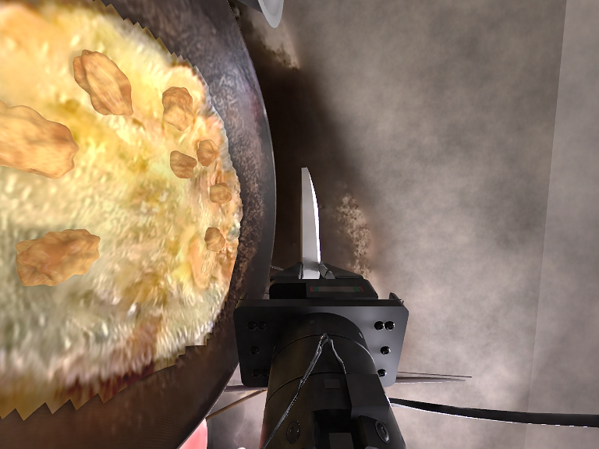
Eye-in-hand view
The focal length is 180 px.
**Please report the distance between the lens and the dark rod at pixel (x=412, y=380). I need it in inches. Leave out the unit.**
31.9

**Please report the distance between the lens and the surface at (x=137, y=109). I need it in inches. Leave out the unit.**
10.3

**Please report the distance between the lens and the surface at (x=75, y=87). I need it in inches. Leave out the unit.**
7.7

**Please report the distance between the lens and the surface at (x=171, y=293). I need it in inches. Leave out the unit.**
13.0

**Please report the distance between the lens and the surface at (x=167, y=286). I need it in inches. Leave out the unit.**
12.6

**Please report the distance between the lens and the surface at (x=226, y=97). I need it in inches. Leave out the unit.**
16.8

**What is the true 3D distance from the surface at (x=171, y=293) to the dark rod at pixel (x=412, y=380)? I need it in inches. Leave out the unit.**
40.7

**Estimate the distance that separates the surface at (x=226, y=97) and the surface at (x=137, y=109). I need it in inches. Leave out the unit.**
8.6

